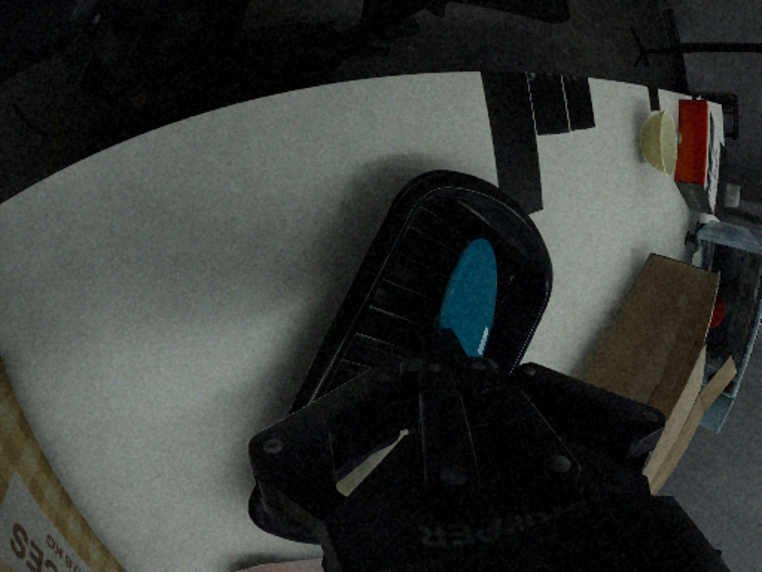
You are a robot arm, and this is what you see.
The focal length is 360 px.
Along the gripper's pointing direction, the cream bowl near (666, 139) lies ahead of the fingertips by 0.211 metres.
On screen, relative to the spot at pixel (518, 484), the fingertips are higher.
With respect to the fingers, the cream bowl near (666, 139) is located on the right.
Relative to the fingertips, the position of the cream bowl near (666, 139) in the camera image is higher.
